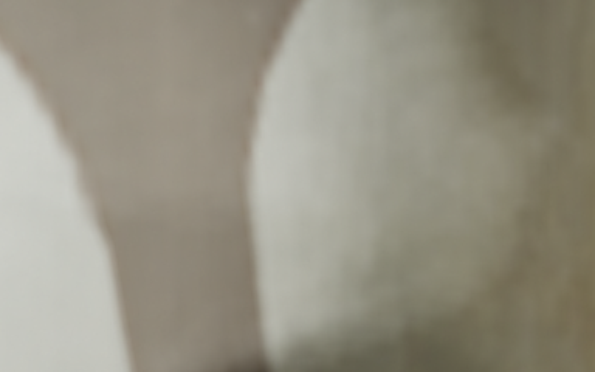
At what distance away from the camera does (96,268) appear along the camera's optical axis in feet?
0.061

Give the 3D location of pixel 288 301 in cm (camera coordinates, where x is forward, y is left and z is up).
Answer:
(2.2, 0.0, -0.5)

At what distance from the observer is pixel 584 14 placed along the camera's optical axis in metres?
0.024

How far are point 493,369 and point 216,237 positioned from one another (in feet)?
0.063

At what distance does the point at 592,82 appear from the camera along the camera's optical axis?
2.6 centimetres

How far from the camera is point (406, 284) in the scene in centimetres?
2.4

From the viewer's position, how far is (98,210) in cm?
1.8

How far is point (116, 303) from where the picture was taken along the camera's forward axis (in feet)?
0.063

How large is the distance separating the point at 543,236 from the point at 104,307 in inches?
0.93

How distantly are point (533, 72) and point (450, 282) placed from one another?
0.012 metres

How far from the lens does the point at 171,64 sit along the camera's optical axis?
0.71 inches

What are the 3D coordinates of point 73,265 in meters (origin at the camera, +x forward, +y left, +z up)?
(0.018, 0.009, -0.003)

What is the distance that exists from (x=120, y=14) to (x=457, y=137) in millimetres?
16

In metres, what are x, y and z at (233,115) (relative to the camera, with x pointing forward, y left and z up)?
(0.019, 0.003, 0.003)

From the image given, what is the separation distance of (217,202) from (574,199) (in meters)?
0.021

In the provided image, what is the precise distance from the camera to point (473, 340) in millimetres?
27

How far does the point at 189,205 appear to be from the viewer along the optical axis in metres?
0.020
